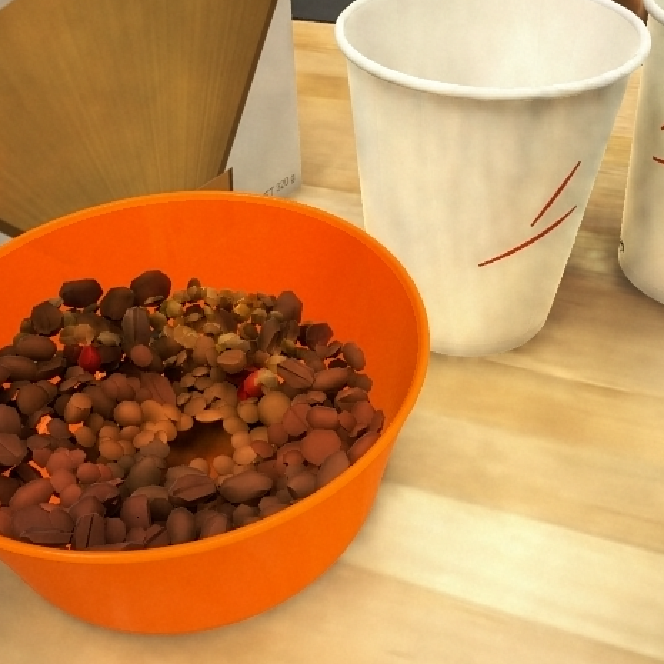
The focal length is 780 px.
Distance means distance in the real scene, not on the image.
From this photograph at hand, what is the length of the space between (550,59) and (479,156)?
0.068 m

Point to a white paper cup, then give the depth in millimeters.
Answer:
(476, 223), 198 millimeters

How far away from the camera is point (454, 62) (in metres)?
0.240

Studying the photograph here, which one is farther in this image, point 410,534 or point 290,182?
point 290,182

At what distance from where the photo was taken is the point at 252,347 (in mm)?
212

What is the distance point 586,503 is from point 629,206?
104mm

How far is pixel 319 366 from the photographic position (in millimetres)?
203

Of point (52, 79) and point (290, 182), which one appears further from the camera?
point (290, 182)

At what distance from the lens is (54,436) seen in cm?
17.9

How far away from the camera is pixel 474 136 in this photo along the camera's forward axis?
0.590 feet

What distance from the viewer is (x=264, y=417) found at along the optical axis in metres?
0.194

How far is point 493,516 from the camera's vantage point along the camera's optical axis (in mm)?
192

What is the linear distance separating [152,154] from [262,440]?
103mm

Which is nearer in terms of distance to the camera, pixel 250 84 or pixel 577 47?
pixel 577 47

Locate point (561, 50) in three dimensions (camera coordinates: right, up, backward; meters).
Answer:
(0.067, 0.081, -0.226)

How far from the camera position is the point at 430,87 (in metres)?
0.172

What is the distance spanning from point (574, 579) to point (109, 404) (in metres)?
0.118

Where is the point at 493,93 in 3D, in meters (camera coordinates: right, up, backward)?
(0.035, 0.052, -0.169)
